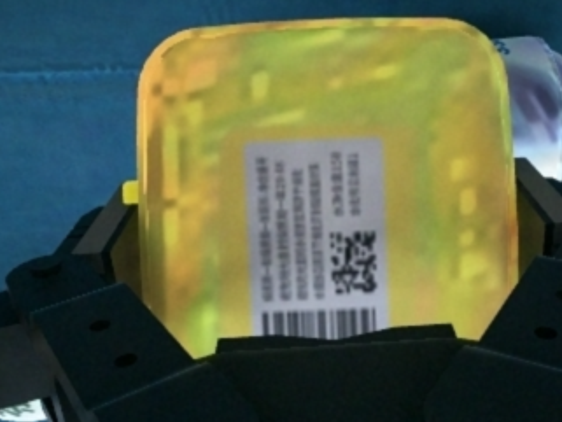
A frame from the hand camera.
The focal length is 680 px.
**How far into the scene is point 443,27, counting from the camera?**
Approximately 120 millimetres

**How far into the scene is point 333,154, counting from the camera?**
Approximately 122 millimetres

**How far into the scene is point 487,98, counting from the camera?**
Approximately 119 millimetres

